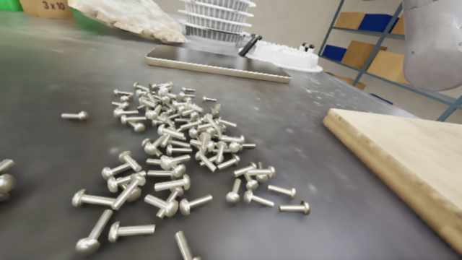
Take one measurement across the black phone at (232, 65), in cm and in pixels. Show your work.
True span ≈ 16.8 cm
Edge pixels: (147, 54), (285, 72)
Span in pixels = √((285 - 147)² + (72 - 54)²) = 139 px
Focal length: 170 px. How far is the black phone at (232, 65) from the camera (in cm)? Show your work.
Distance from the camera = focal length × true span / span in pixels = 170 × 16.8 / 139 = 20.5 cm
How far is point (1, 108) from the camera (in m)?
0.080
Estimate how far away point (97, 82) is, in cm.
12.0
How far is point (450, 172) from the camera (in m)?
0.078
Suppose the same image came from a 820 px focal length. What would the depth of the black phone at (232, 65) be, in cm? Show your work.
Distance from the camera = focal length × true span / span in pixels = 820 × 16.8 / 139 = 99.1 cm
